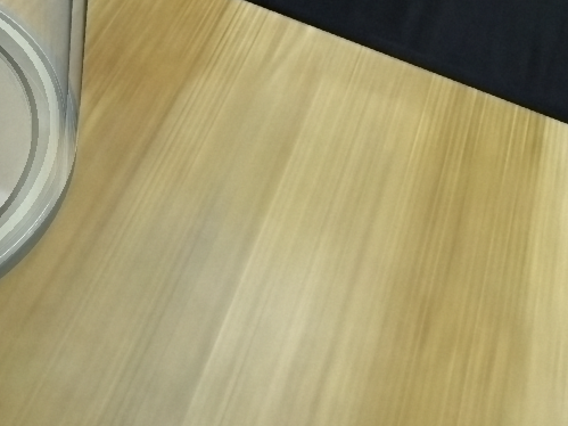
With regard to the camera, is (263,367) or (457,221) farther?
(457,221)

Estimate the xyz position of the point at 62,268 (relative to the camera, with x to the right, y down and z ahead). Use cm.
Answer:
(-4.1, 1.0, 15.8)

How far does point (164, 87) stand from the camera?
0.19 metres

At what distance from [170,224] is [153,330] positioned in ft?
0.07

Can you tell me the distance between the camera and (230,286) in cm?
16.5

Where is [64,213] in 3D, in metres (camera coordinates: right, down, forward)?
(-0.043, 0.000, 0.165)

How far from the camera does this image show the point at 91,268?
0.524 ft

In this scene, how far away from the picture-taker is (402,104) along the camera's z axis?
201mm

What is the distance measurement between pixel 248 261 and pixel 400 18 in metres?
1.23

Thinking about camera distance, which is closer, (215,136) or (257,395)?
(257,395)

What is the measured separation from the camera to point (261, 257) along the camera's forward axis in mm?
170

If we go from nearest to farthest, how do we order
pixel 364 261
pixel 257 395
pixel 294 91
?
pixel 257 395 < pixel 364 261 < pixel 294 91

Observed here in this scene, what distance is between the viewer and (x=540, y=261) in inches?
7.29

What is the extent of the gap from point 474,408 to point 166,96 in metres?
0.09

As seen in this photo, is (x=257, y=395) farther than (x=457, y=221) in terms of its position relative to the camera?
No

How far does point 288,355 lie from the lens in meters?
0.16

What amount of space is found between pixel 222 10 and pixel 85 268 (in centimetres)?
7.8

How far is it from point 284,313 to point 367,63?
72mm

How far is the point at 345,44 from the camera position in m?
0.21

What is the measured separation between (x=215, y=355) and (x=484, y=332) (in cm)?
5.3

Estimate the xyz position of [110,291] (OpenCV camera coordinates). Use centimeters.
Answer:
(-3.2, 1.4, 15.8)

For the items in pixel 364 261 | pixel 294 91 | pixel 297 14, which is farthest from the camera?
pixel 297 14

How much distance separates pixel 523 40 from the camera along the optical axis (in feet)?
4.53
